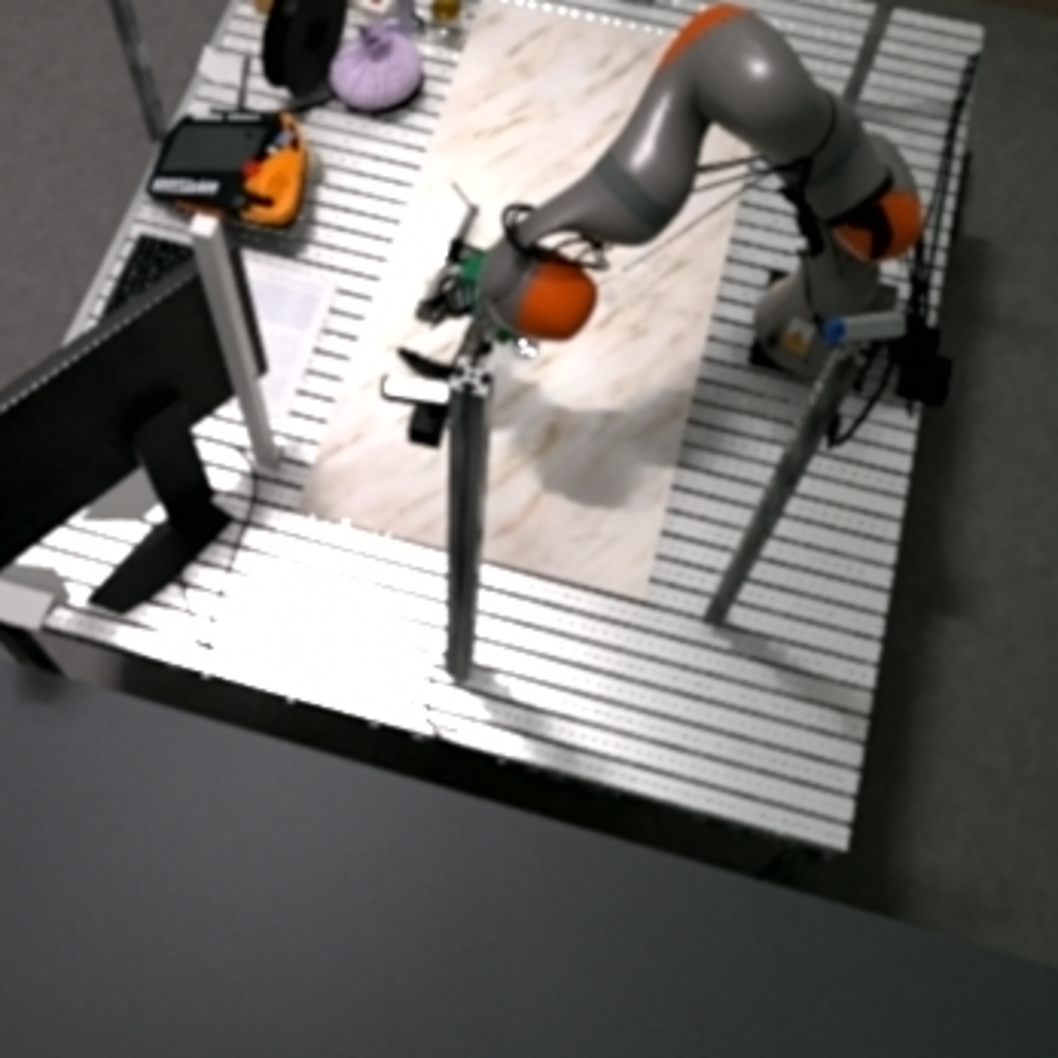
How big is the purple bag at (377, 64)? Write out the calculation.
Physical span ≈ 18.1 cm
Edge pixels: (332, 87), (415, 45)
Span in the image = √((415 - 332)² + (87 - 45)²) = 93 px
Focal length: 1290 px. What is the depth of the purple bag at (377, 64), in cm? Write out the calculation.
Depth = focal length · physical span / span in the image = 1290 · 18.1 / 93 = 251.1 cm
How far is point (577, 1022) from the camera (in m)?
1.856
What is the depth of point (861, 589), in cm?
212.7
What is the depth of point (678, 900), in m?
1.925
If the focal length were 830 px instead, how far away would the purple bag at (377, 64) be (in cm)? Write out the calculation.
Depth = focal length · physical span / span in the image = 830 · 18.1 / 93 = 161.5 cm
